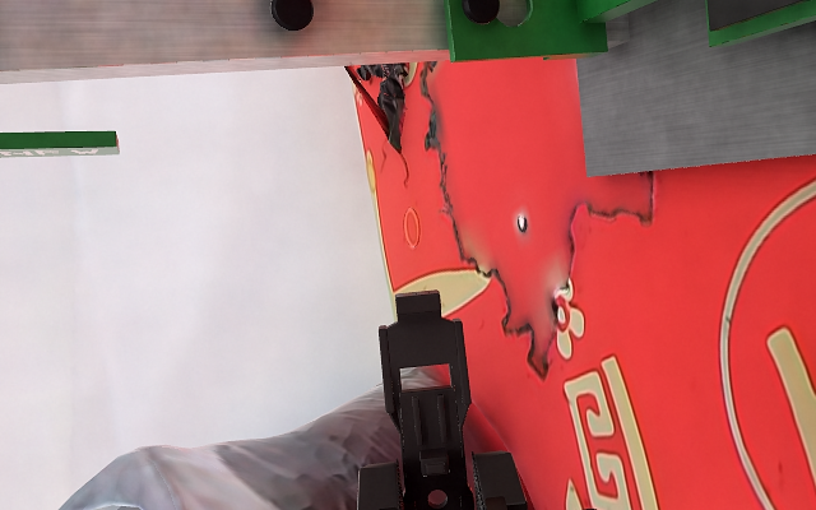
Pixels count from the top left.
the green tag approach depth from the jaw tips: 9.6 centimeters
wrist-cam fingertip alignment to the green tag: left 9.6 centimeters, up 5.2 centimeters
